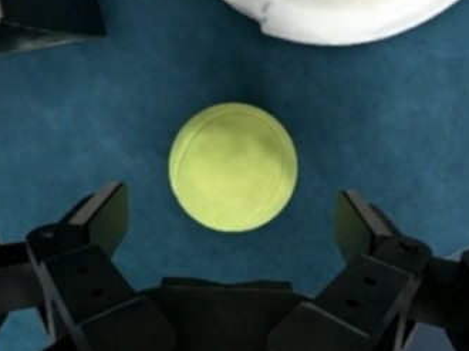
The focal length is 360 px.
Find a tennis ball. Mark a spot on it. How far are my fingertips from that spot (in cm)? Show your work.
Where the fingertips would meet: at (232, 202), depth ≈ 15.2 cm
Tennis ball: at (239, 185), depth ≈ 15.6 cm
Forward = object depth - fingertip depth = 15.6 - 15.2 = 0.4 cm
Right of the fingertips ≈ 0.3 cm
Down from the fingertips ≈ -0.7 cm
Straight-line distance = √(forward² + right² + down²) = √(0.4² + 0.3² + (-0.7)²) = 0.9 cm
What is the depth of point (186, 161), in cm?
16.3
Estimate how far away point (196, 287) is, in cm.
8.2
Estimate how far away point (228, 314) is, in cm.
7.4
